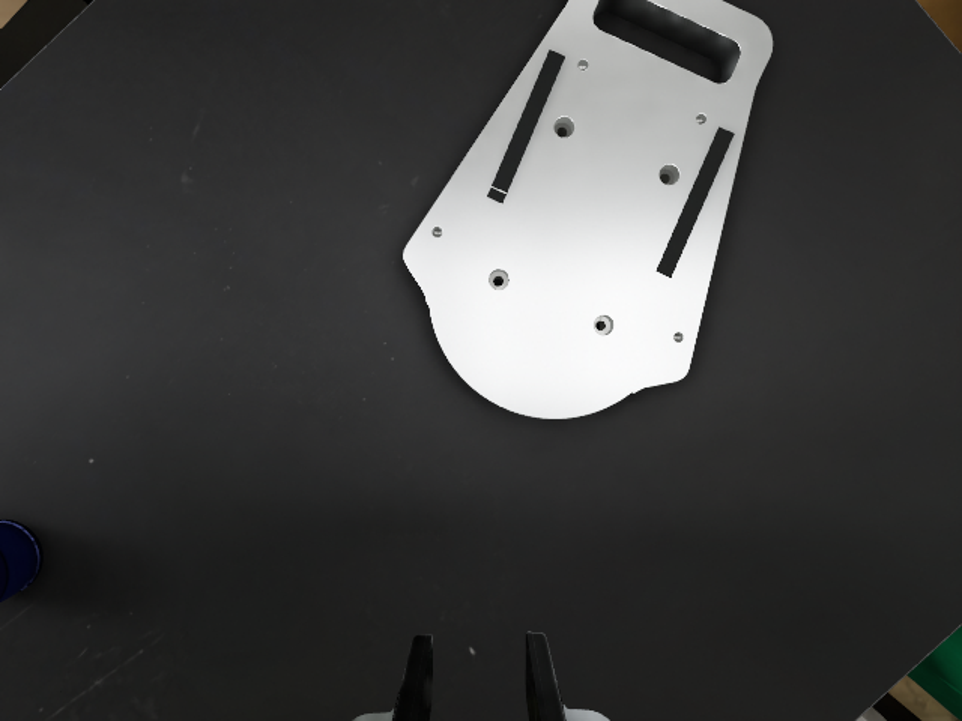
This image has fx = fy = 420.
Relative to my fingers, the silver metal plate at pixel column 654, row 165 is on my right.
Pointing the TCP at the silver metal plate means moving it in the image up.
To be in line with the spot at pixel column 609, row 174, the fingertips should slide 0.079 m right.
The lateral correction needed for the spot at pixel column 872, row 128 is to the right.
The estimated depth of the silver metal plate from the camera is 0.259 m.
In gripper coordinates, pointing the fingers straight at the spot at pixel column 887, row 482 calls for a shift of 0.274 m right and 0.011 m up.
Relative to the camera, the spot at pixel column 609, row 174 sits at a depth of 0.258 m.
